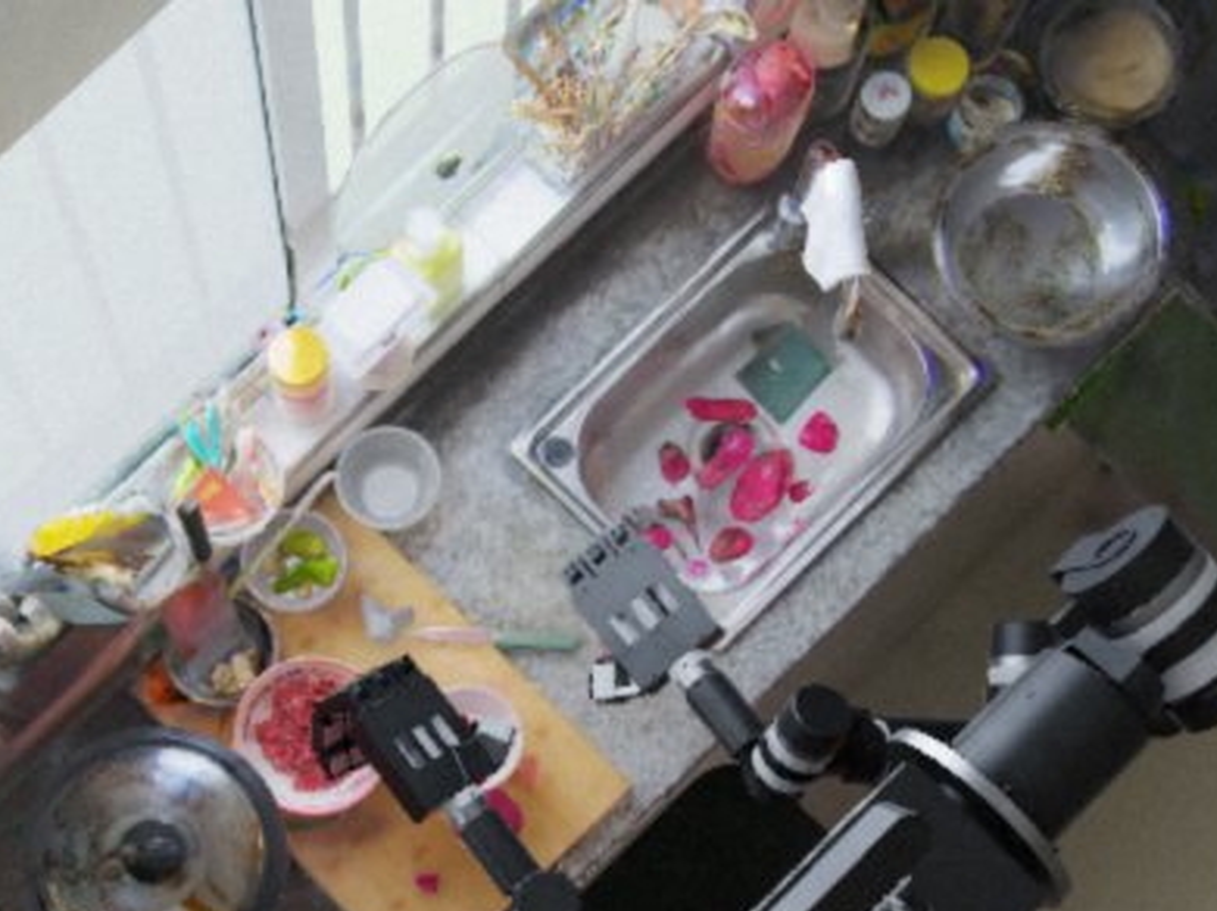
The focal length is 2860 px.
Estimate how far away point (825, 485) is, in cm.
356.2
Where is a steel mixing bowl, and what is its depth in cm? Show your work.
Pixel: (1056, 276)
Edges: (929, 230), (1172, 230)
Apparent size = 1172 - 929 = 243 px
True size ≈ 28.4 cm
Depth = focal length * true size / apparent size = 2860 * 28.4 / 243 = 334.3 cm
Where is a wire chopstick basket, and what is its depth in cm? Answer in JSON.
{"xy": [600, 132], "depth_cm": 320.3}
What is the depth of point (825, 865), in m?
2.381
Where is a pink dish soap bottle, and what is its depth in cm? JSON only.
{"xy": [756, 92], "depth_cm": 326.8}
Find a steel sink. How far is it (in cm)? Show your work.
Pixel: (903, 407)
Edges: (649, 310), (856, 517)
Apparent size = sqrt((856 - 649)^2 + (517 - 310)^2) = 293 px
True size ≈ 35.1 cm
Depth = focal length * true size / apparent size = 2860 * 35.1 / 293 = 342.6 cm
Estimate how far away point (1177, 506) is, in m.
4.013
